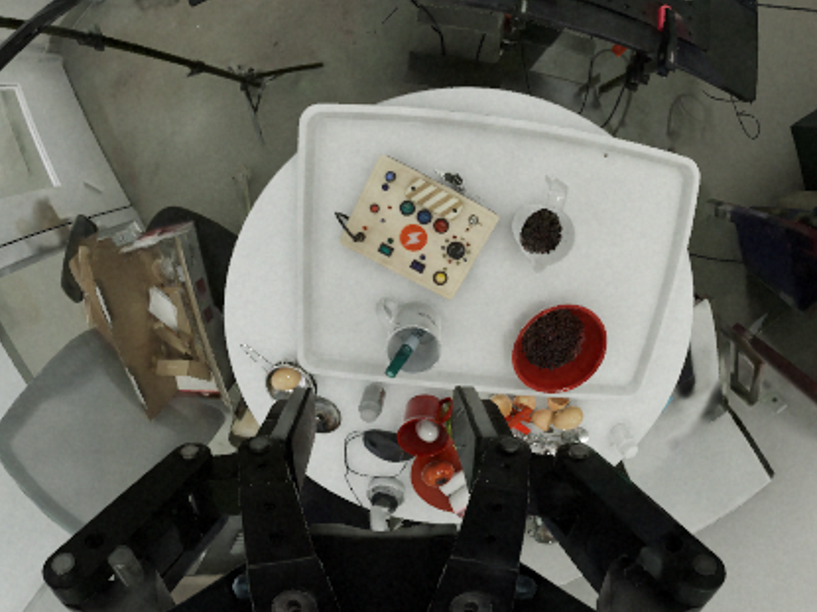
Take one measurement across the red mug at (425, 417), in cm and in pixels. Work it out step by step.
Actual size: about 11.7 cm
Opposite edges: (421, 456), (428, 393)
Size in the image = sqrt((428 - 421)^2 + (456 - 393)^2) = 63 px
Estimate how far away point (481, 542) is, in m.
0.061
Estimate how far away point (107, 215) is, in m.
1.270
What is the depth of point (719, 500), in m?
0.770
